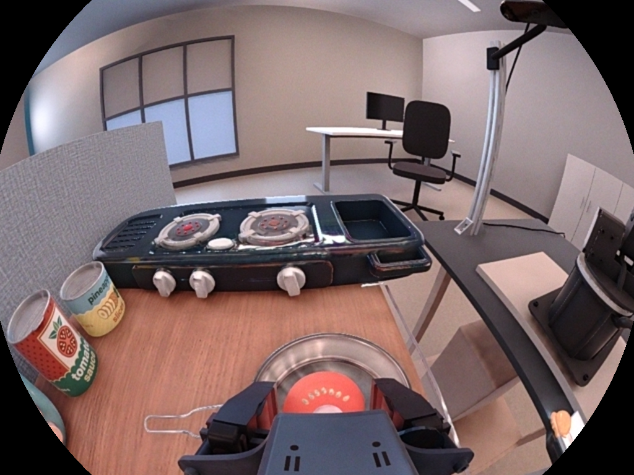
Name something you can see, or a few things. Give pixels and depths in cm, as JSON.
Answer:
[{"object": "tomato sauce can", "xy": [90, 351], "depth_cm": 11.5}, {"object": "dark toy stove", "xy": [304, 224], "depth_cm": 25.2}]

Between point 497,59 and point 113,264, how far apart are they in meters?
0.590

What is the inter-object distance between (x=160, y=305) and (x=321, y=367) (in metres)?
0.181

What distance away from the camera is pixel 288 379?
14.2 cm

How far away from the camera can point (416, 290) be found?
1198mm

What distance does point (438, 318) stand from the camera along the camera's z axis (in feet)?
3.308

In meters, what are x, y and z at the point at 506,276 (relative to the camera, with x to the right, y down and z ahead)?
(0.256, 0.052, 0.226)

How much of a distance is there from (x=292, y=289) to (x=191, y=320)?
107 mm

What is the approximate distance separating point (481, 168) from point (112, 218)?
2.039ft

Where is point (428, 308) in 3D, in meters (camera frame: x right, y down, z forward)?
(0.266, 0.170, 0.478)

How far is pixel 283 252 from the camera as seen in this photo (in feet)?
0.694

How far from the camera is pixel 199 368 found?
0.144m

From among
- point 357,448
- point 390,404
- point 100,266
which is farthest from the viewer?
point 100,266

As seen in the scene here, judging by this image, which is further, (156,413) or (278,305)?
(278,305)

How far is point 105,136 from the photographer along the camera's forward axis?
228 mm

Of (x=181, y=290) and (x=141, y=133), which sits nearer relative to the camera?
(x=181, y=290)

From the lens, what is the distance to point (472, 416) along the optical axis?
16.92 inches

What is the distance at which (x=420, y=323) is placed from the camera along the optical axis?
0.510m
